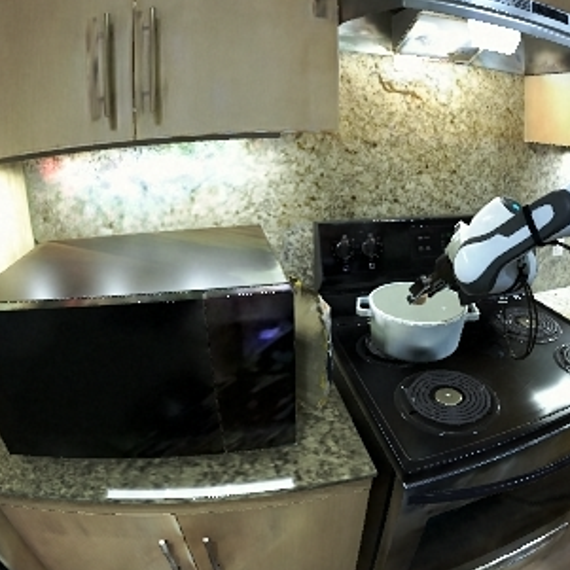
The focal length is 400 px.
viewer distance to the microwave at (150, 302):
584mm
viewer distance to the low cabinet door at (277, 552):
779mm
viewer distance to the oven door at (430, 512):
657mm
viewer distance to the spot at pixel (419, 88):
1012mm
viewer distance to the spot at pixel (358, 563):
891mm
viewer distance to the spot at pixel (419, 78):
1001mm
